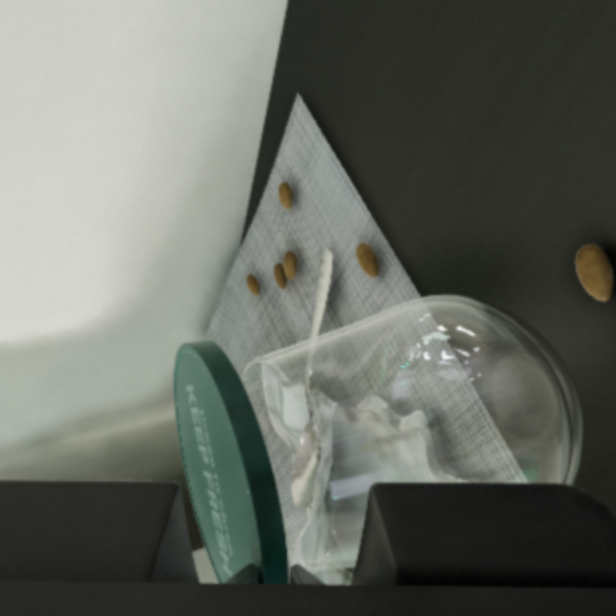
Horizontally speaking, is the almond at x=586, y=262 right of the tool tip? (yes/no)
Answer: yes
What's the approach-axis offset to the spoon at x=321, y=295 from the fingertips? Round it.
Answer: 8 in
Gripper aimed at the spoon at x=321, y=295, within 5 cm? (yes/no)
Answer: yes
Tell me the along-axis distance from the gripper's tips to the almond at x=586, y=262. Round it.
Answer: 3 in
